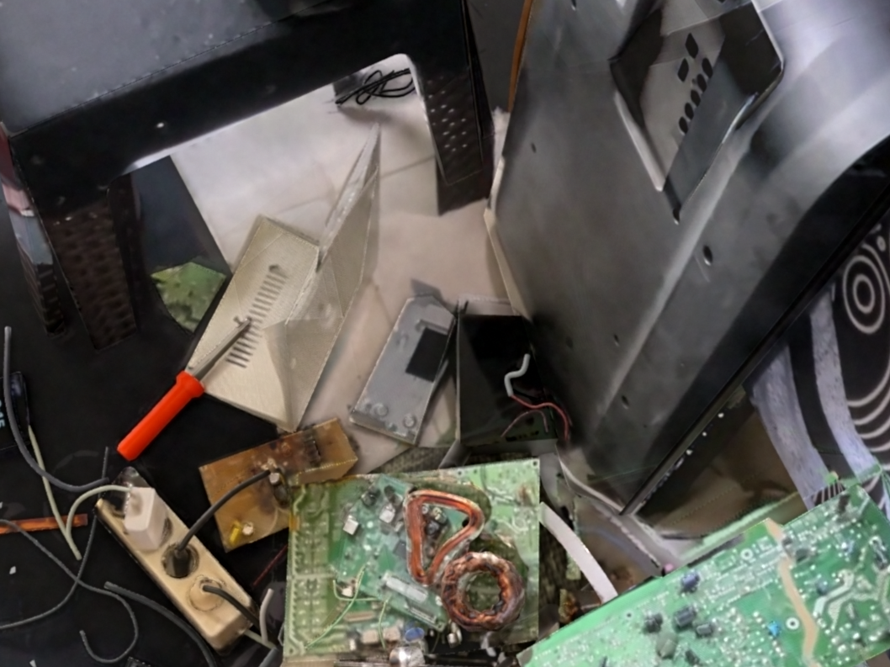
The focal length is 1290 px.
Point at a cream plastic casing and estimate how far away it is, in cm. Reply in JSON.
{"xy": [280, 328], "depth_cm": 154.3}
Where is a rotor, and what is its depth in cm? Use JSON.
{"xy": [407, 661], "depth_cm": 121.0}
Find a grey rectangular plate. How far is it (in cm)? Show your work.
Position in the image: (405, 353)
Endpoints: (381, 354), (436, 375)
Size in pixels = sqrt((436 - 381)**2 + (375 - 354)**2) = 59 px
Real size ~ 7.1 cm
Distance from the camera = focal length * real size / size in pixels = 1290 * 7.1 / 59 = 155.2 cm
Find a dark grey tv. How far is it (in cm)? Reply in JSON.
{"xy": [647, 74], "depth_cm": 105.7}
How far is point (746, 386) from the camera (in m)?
1.313
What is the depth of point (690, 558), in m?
1.477
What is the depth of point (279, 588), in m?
1.436
